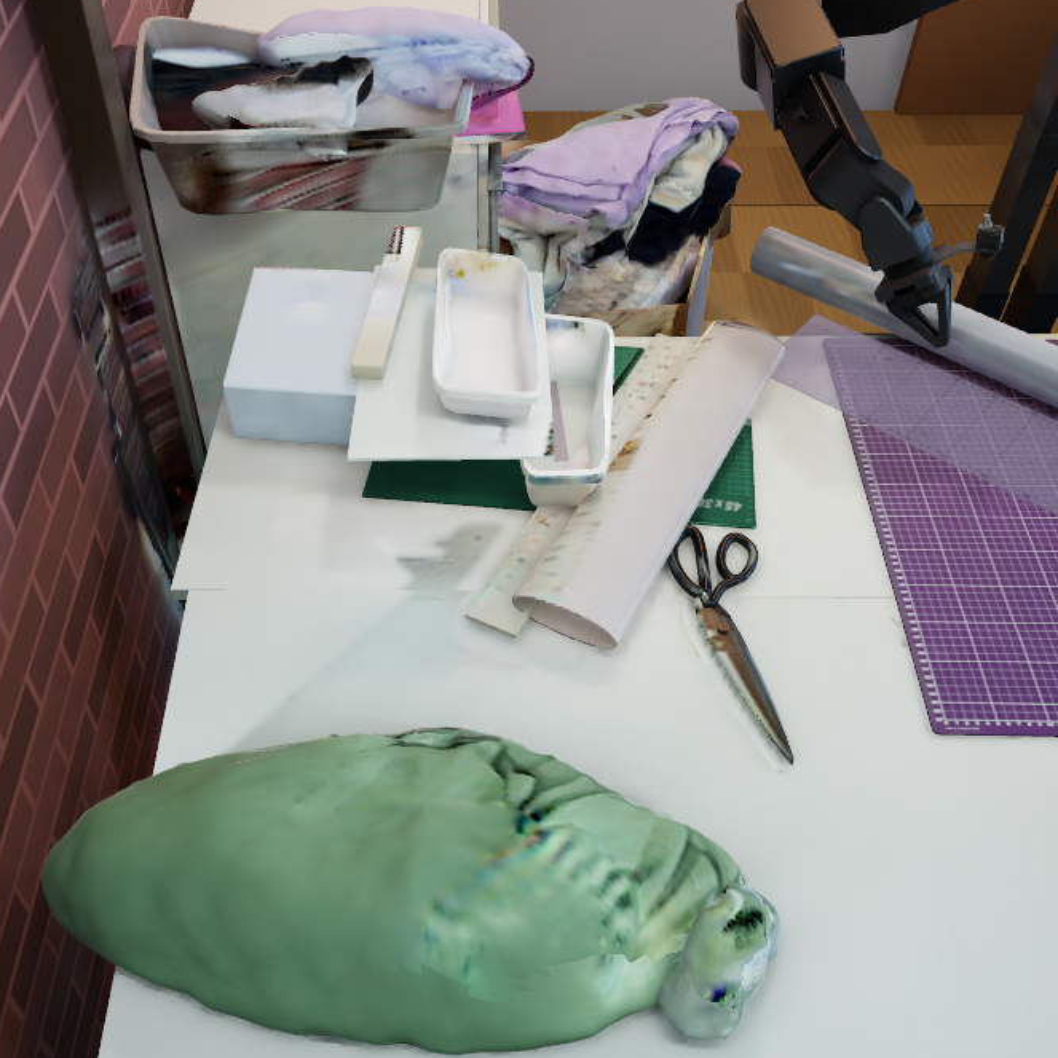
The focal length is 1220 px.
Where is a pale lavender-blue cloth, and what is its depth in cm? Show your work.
Position in the image: (415, 59)
Edges: (271, 29), (532, 76)
Apparent size = √((532 - 271)² + (76 - 29)²) = 265 px
Physical size ≈ 38.4 cm
Depth = focal length · physical size / apparent size = 1220 · 38.4 / 265 = 176.8 cm
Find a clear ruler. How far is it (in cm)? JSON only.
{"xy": [932, 393], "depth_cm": 149.2}
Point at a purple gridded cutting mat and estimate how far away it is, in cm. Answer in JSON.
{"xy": [958, 610], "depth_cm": 126.9}
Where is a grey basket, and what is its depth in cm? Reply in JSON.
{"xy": [276, 169], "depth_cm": 166.8}
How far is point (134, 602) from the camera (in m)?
1.966
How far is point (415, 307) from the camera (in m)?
1.486
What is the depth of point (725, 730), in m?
1.181
